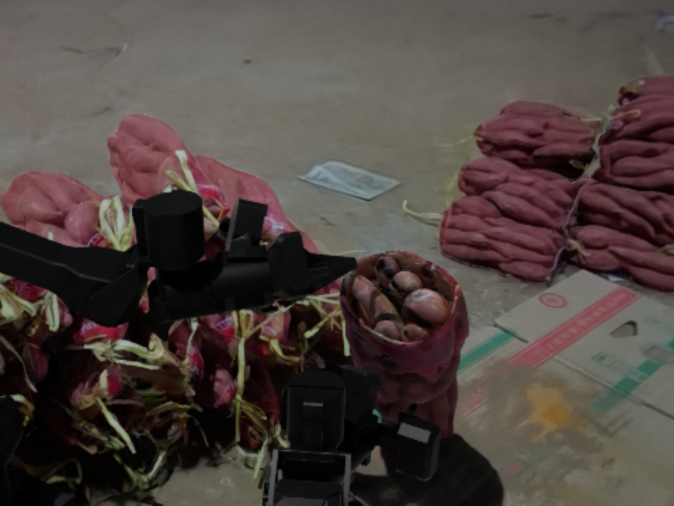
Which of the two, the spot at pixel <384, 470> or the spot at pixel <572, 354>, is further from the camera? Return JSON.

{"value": "spot at pixel <572, 354>"}

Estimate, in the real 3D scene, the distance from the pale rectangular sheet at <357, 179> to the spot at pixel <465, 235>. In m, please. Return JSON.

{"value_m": 0.57}

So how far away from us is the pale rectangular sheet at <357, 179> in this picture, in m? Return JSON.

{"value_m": 2.75}

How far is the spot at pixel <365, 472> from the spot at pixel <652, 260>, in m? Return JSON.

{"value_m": 1.31}

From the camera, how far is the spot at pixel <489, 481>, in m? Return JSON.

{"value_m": 1.18}

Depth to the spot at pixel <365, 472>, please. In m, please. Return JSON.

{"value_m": 1.18}

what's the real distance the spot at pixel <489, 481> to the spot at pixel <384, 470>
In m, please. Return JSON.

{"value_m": 0.14}

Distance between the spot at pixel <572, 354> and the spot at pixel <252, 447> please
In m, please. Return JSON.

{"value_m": 0.62}

